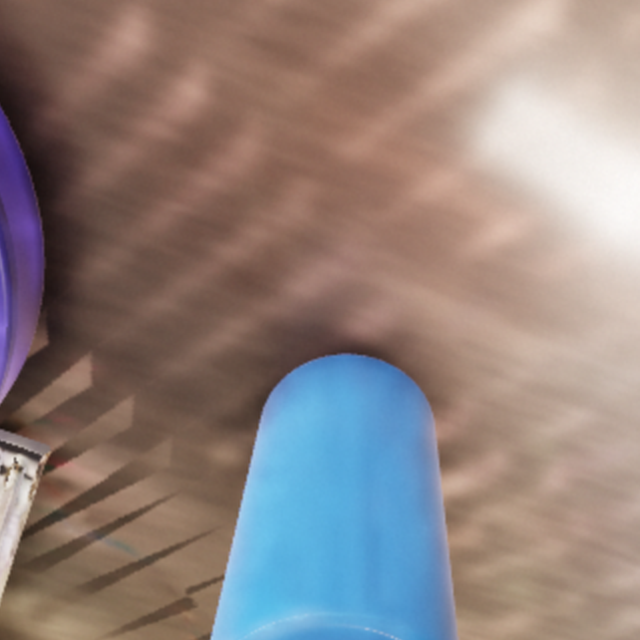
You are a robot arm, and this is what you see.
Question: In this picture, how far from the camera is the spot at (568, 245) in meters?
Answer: 0.141 metres

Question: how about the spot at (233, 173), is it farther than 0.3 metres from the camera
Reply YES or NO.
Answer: NO

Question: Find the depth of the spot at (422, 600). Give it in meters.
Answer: 0.103 metres

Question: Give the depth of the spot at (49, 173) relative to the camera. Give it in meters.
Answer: 0.141 metres

